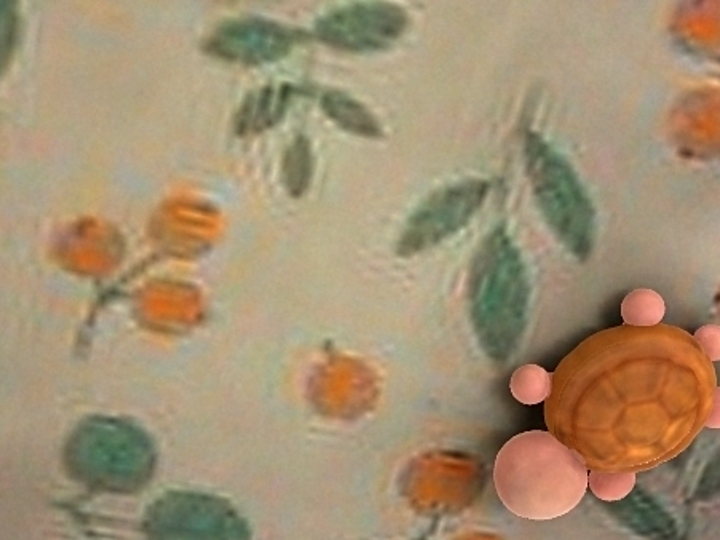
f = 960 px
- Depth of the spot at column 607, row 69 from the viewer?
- About 11.0 inches
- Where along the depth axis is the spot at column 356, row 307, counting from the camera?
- About 11.9 inches
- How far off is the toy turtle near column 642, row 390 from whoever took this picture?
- About 11.4 inches
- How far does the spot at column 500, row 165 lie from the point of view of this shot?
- About 11.3 inches
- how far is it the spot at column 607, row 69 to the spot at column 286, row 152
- About 3.8 inches
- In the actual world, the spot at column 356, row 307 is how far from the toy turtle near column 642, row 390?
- About 3.5 inches
